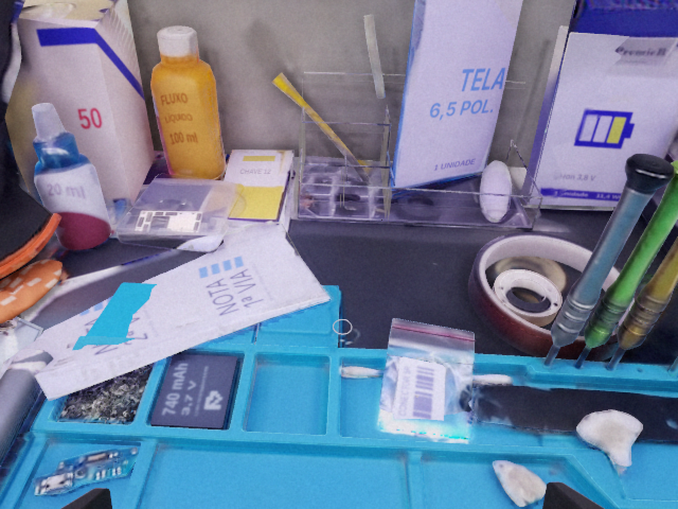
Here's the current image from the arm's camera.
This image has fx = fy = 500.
What is the true 3D distance from the tape rolls at pixel (504, 326) to the small zip bag at pixel (431, 365)?
[1] 7 mm
[2] 26 mm
[3] 51 mm
[4] 13 mm
=> 3
If I drew a straight line from the blue charging board at pixel (96, 460) to the clear parts box at pixel (164, 214), how long would it be?
[1] 163 mm
[2] 91 mm
=> 1
For this image, determine the depth of the orange bottle at pixel (184, 148).
[1] 718 mm
[2] 345 mm
=> 2
Is the clear parts box at pixel (164, 214) or point (186, 370) the nearer one?
[1] the clear parts box at pixel (164, 214)
[2] point (186, 370)
=> 2
Work out how far the small zip bag at pixel (431, 365) is from the camera's viewpoint.
[1] 387 mm
[2] 239 mm
=> 2
Which is more close to camera, the tape rolls at pixel (504, 326) or the blue charging board at pixel (96, 460)?
[1] the tape rolls
[2] the blue charging board
=> 2
Which is the closer of the two, point (370, 355) or point (155, 257)?
[1] point (370, 355)
[2] point (155, 257)
=> 1
From the orange bottle at pixel (184, 148), how far is point (491, 474)?
[1] 273 mm
[2] 965 mm
[3] 513 mm
=> 1
